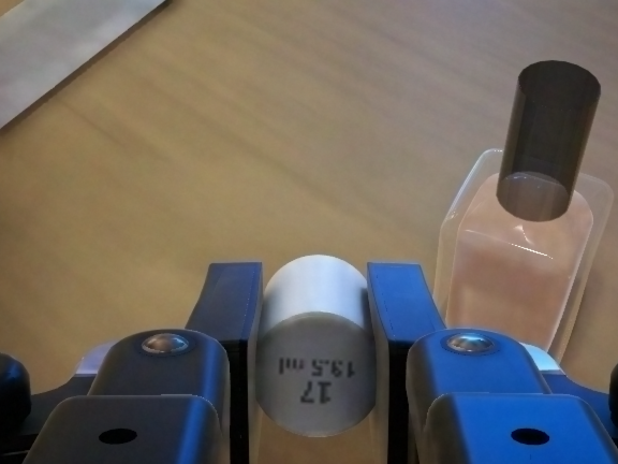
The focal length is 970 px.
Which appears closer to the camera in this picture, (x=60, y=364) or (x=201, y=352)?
(x=201, y=352)

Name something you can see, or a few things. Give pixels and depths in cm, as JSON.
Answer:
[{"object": "white strip", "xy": [64, 35], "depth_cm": 27.3}, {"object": "pink small bottle", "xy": [528, 250], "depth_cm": 16.6}]

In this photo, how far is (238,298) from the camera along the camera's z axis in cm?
11.9

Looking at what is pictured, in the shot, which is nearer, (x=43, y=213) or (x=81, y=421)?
(x=81, y=421)

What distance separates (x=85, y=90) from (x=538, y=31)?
0.129 m

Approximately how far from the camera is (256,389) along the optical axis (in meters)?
0.119

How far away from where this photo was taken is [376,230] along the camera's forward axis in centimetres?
22.4

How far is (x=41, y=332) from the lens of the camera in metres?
0.204

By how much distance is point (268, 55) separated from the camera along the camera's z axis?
271mm

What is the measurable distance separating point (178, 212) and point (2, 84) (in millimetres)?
68

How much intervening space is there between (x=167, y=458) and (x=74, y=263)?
16.2 cm

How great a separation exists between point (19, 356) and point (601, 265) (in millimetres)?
128

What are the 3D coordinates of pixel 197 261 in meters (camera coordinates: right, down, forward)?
(-0.025, 0.007, 0.217)

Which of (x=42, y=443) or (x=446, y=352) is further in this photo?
(x=446, y=352)

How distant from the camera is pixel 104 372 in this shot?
3.43 inches

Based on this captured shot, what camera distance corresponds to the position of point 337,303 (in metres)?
0.122

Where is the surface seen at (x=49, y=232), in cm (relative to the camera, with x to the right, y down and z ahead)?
(-6.0, 0.0, 22.4)

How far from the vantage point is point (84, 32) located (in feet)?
0.898
